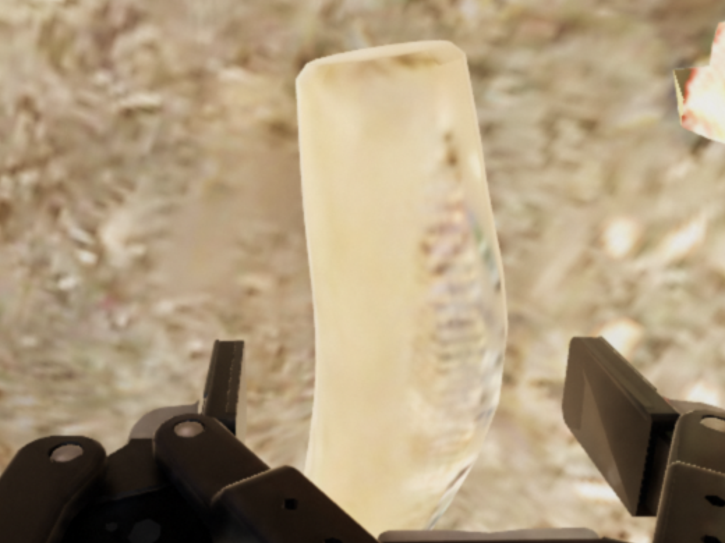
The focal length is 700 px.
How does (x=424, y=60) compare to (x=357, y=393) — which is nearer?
(x=424, y=60)

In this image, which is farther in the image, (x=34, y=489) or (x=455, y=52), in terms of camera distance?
(x=455, y=52)

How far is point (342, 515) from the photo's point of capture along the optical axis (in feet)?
0.288

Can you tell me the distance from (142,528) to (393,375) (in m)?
0.064

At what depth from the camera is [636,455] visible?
0.442 feet

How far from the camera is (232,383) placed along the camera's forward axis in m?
0.134

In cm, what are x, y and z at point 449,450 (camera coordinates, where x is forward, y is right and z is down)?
(16.2, 1.9, 4.0)

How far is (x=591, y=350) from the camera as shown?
0.155 m

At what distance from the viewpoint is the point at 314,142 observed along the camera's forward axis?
0.476ft

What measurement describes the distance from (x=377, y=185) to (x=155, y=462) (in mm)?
67

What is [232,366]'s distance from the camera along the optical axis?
0.462 ft

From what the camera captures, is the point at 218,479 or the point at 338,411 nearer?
the point at 218,479

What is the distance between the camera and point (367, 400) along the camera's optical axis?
157 mm

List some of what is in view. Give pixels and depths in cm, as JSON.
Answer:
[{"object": "sickle", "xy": [391, 462], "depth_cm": 16.1}]

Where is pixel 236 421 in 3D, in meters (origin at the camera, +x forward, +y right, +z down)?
(0.123, -0.022, 0.026)

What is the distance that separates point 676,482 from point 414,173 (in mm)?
70

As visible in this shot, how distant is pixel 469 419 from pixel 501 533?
0.205ft

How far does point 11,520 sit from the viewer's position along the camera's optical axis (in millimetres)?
89
